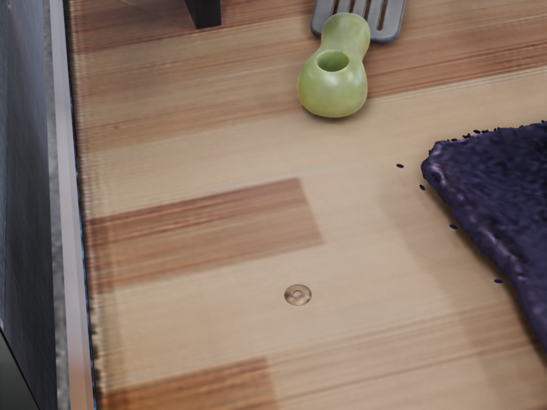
Q1. Does the camera see the light green toy near (345, 41) at a greater distance than the spot at (497, 221)?
A1. Yep.

Q2. I'm trying to figure out if the spot at (372, 21) or the spot at (511, 133) is closer to the camera. Which?
A2. spot at (511, 133)

Q3. Would you say the spot at (357, 2) is behind the spot at (459, 161), depth-wise, from the camera's view?
A3. Yep.

Q4. From this vantage point, how far off is the spot at (505, 219)? [cm]
A4. 19.3

Q5. In this image, is the spot at (509, 146) over 50cm away from the camera?
A5. Nope.

